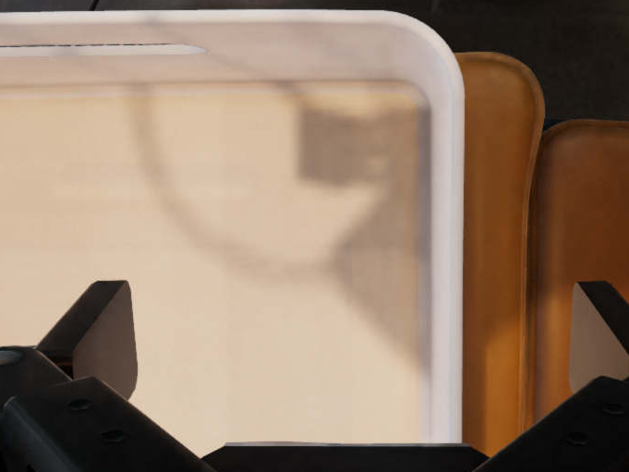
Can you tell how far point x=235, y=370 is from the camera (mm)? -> Around 451 millimeters
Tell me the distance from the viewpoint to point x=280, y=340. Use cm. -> Around 44.6 centimeters
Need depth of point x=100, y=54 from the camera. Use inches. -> Around 13.6 inches
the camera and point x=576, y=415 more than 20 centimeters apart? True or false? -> False
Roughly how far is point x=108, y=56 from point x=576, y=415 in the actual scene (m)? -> Around 0.293 meters
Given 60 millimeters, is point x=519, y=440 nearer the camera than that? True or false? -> False
